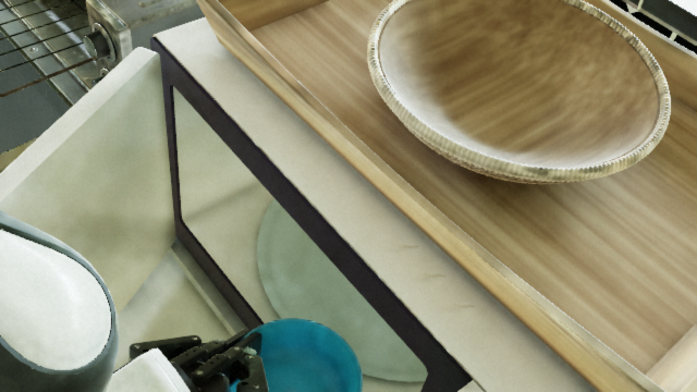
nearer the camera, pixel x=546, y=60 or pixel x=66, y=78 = pixel x=546, y=60
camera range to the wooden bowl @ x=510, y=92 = 65.9 cm
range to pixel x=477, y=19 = 68.6 cm
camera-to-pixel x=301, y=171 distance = 58.9 cm
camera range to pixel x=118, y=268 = 75.9 cm
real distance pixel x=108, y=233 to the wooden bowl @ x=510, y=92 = 39.8 cm
